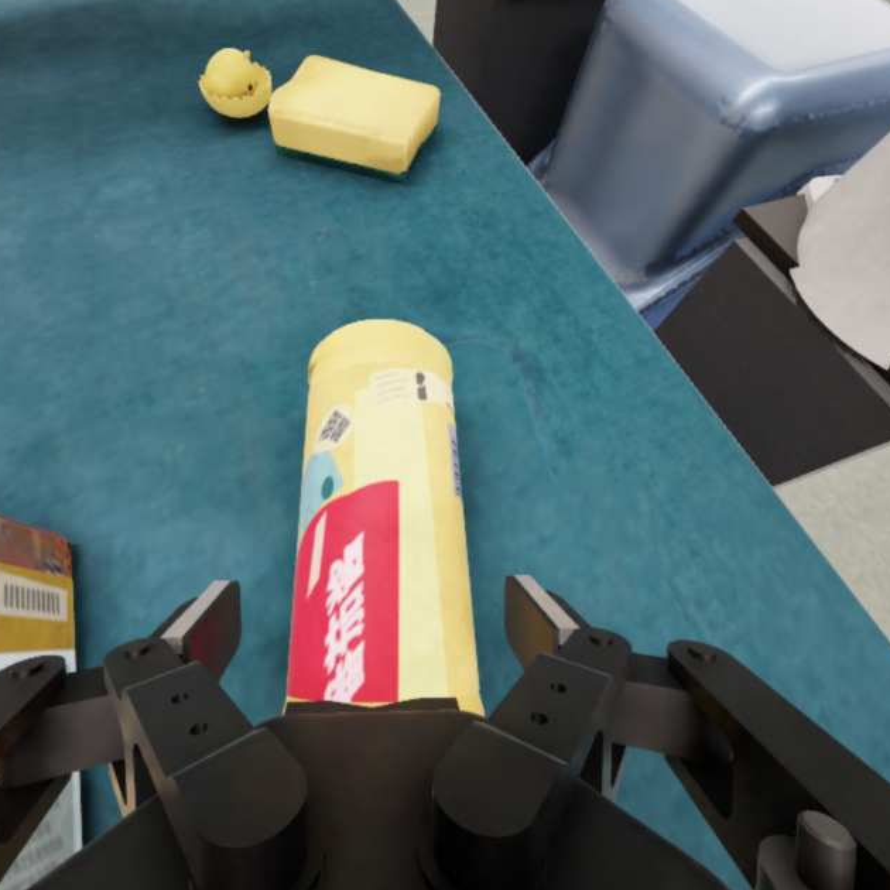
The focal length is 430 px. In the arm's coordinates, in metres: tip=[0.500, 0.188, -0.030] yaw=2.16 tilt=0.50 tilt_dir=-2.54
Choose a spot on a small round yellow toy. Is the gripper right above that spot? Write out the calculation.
Small round yellow toy: at (229, 72)
Spot straight below the gripper: (375, 605)
Error right in the image ≈ -0.092 m
Error up in the image ≈ 0.326 m
Image right, in the arm's axes = (cos(yaw), sin(yaw)) = (cos(2.16), sin(2.16)) = (-0.556, 0.831)
Image up, in the arm's axes = (-sin(yaw), cos(yaw)) = (-0.831, -0.556)
Move = error right * image right + error up * image up = -0.092 * (-0.556, 0.831) + 0.326 * (-0.831, -0.556) = (-0.220, -0.258) m
Goal = tip + move = (0.500, 0.188) + (-0.220, -0.258) = (0.280, -0.070) m
Length of the move = sqrt((-0.220)^2 + (-0.258)^2) = 0.339 m
Lined up (within 0.02 m)? 0.339 >= 0.02, so no
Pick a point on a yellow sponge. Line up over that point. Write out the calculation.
Yellow sponge: at (376, 115)
Spot straight below the gripper: (375, 605)
Error right in the image ≈ 0.004 m
Error up in the image ≈ 0.286 m
Image right, in the arm's axes = (cos(yaw), sin(yaw)) = (cos(2.16), sin(2.16)) = (-0.556, 0.831)
Image up, in the arm's axes = (-sin(yaw), cos(yaw)) = (-0.831, -0.556)
Move = error right * image right + error up * image up = 0.004 * (-0.556, 0.831) + 0.286 * (-0.831, -0.556) = (-0.240, -0.156) m
Goal = tip + move = (0.500, 0.188) + (-0.240, -0.156) = (0.260, 0.032) m
Length of the move = sqrt((-0.240)^2 + (-0.156)^2) = 0.286 m
Lined up already (within 0.02 m)? 0.286 >= 0.02, so no
